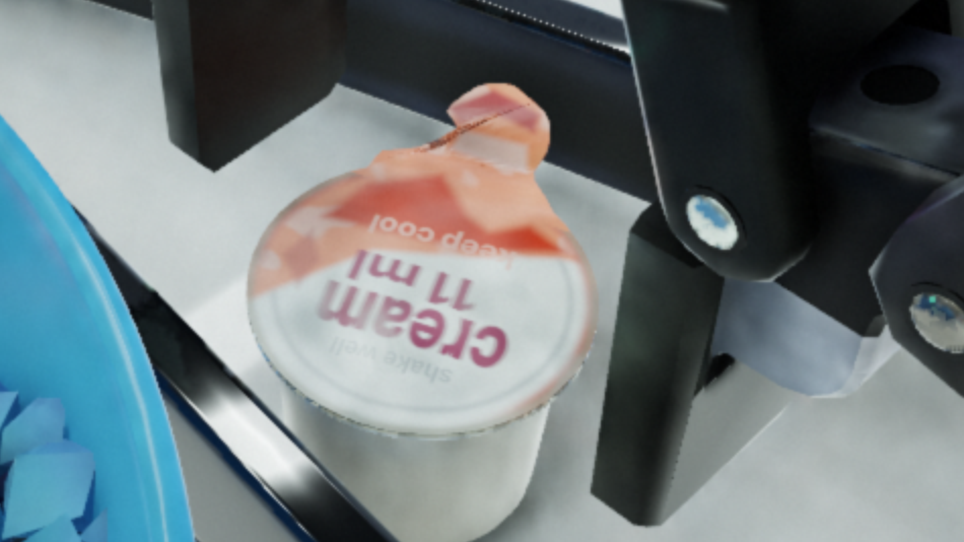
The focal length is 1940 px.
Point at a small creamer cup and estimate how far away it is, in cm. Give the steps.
Position in the image: (467, 256)
Opposite edges: (355, 170), (533, 462)
Size in pixels = √((533 - 355)² + (462 - 170)²) = 342 px
Physical size ≈ 3.5 cm
Distance = focal length × physical size / size in pixels = 1940 × 3.5 / 342 = 19.9 cm
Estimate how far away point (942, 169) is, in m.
0.124
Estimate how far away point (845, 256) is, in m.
0.134
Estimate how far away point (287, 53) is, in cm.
20.0
